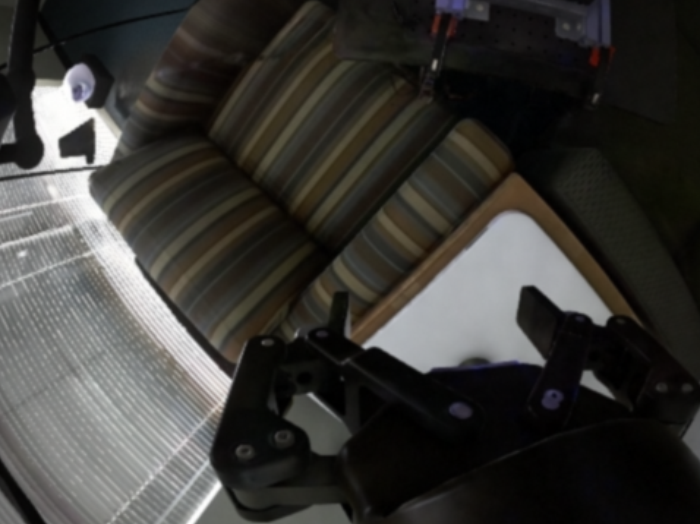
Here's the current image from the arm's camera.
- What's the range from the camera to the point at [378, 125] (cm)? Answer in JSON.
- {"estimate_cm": 74.7}
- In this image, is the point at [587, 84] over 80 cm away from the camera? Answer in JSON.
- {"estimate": false}
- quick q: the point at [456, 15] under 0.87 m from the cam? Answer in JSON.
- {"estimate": true}
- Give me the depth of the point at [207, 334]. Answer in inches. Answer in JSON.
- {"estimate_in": 26.4}
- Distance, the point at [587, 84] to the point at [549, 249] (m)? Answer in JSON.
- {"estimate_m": 0.284}
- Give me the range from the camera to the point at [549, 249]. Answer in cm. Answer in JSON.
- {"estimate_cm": 50.6}
